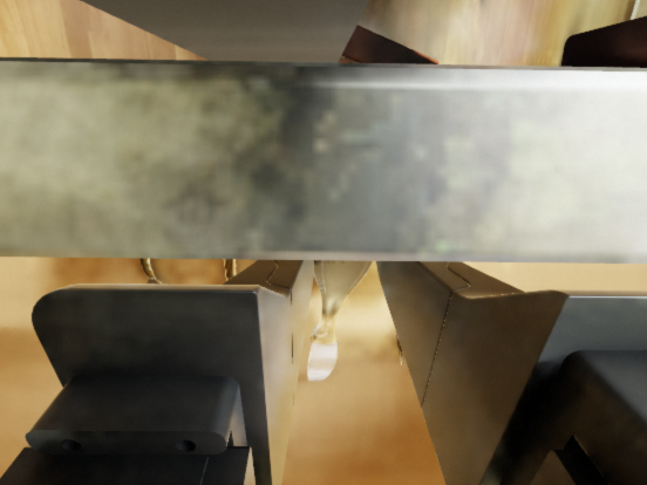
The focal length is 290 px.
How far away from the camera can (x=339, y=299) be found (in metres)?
0.140

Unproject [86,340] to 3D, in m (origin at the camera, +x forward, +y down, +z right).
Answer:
(0.039, 0.012, -0.031)

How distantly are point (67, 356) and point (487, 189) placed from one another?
0.055 metres

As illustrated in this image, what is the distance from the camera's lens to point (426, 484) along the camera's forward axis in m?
0.375

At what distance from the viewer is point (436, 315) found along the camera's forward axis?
0.225 ft

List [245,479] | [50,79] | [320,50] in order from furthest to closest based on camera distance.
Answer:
[320,50], [245,479], [50,79]

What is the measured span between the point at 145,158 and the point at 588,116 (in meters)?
0.035

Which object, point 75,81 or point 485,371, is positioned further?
point 485,371

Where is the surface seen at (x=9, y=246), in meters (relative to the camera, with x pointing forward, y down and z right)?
(0.026, 0.000, -0.028)

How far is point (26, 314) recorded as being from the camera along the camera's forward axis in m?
0.263

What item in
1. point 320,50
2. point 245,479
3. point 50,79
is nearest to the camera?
point 50,79

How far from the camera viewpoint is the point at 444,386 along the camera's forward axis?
0.069 metres

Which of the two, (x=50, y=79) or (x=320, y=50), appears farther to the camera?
(x=320, y=50)

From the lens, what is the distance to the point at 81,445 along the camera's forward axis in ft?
0.127

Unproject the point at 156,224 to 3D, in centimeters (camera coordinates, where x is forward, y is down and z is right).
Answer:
(2.5, -0.2, -1.5)

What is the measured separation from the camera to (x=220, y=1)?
0.126 meters

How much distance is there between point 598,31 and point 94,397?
1.090m

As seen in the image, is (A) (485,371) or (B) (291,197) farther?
(A) (485,371)

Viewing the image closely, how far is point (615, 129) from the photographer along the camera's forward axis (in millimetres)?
23

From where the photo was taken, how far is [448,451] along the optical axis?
70 mm

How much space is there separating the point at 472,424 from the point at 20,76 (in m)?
0.078

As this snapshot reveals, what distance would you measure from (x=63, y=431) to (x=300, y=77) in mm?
48

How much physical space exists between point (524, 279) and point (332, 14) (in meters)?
0.256
